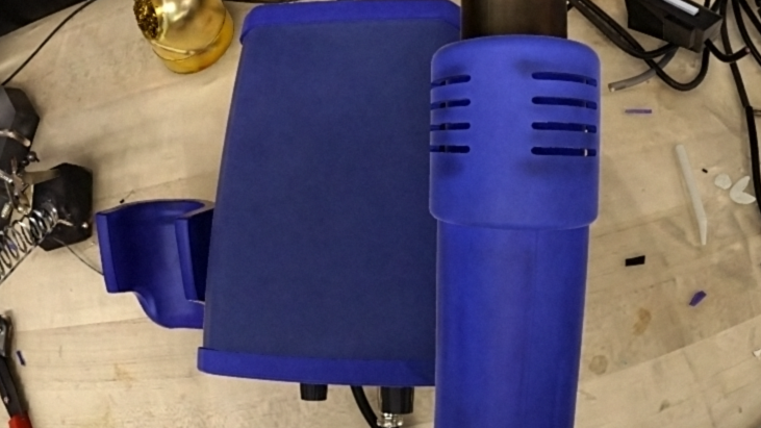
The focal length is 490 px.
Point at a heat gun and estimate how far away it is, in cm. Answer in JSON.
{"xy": [495, 269], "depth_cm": 9.0}
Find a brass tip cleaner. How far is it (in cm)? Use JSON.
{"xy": [189, 5], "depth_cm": 28.6}
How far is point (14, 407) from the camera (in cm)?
22.9
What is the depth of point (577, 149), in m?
0.095
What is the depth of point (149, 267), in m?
0.195
